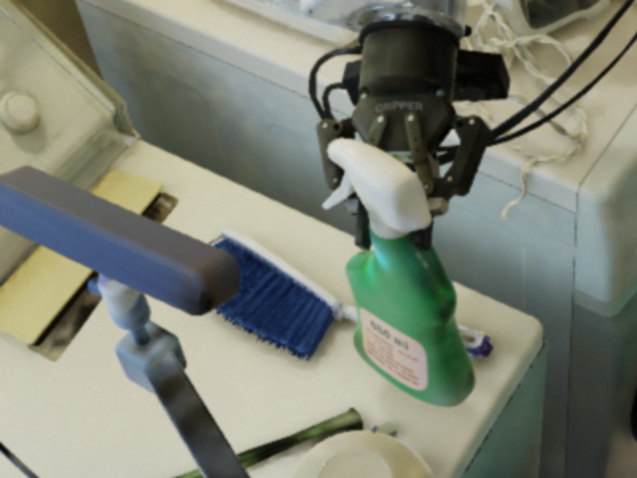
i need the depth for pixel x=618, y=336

Pixel x=618, y=336 appears at a camera distance of 1.37 metres.

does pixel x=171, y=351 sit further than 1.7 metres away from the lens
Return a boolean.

false

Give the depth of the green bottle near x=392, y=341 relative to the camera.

The distance from the camera to the green bottle near x=392, y=341 is 1.11 metres.

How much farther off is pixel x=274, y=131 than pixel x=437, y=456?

From the camera, pixel x=274, y=131 is more distant than pixel x=437, y=456 by 0.33 metres.

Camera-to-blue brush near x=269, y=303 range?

The blue brush near x=269, y=303 has a depth from the camera of 1.26 metres.

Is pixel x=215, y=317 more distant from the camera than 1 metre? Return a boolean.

true

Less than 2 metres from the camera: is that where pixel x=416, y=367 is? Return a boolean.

true

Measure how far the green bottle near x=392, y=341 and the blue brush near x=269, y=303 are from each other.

The actual distance between the green bottle near x=392, y=341 and the blue brush near x=269, y=303 is close to 0.18 metres.

